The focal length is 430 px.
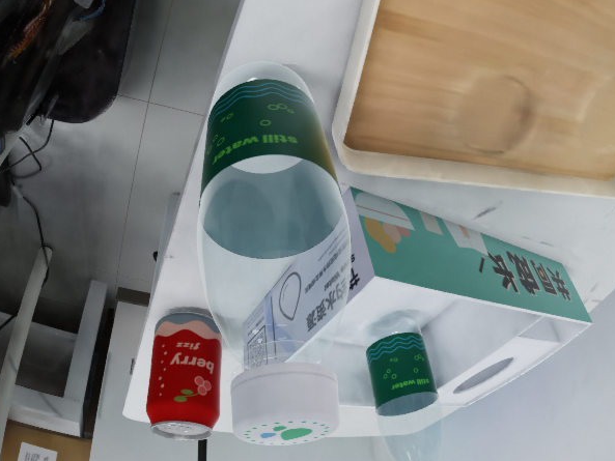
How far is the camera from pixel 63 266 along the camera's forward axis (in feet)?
3.678

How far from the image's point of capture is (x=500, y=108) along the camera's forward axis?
0.263m

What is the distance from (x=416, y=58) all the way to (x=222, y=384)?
463 millimetres

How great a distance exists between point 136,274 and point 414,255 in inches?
41.65

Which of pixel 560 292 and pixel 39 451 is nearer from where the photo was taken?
pixel 560 292

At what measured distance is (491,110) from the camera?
26.3 cm

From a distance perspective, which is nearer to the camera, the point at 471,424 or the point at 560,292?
the point at 560,292

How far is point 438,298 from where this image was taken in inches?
16.80

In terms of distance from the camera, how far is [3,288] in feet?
3.872

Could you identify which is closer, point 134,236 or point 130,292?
point 134,236

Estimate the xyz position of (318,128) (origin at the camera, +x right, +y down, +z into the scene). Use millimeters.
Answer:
(6, -46, 192)

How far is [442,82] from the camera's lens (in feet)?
0.800

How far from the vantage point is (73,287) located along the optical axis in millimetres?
1197

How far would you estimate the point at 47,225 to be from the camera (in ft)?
3.258

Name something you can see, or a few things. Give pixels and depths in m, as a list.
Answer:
- water bottle [418,437]: 0.334 m
- red drink can [191,349]: 0.359 m
- wooden tray [484,32]: 0.222 m

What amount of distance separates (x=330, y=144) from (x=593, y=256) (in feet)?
1.235

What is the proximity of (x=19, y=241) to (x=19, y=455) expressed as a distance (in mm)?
620

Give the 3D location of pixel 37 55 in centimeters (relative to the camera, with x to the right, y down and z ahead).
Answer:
(-34.5, -22.3, 43.9)
